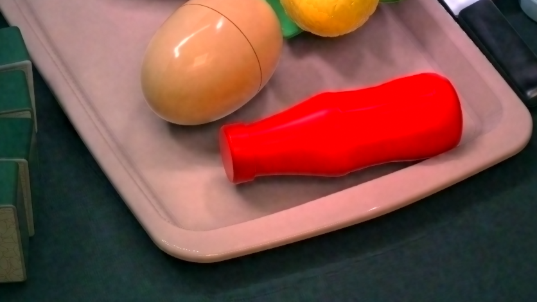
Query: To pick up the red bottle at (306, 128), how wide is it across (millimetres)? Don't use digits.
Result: Twenty-nine millimetres.
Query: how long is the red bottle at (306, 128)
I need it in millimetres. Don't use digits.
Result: Eighty-five millimetres.
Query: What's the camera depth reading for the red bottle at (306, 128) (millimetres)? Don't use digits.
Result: Seven hundred one millimetres.
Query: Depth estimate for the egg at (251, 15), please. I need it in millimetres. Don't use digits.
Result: Seven hundred twenty-seven millimetres.
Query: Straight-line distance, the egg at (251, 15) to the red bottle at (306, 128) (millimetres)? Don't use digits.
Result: Fifty-one millimetres.
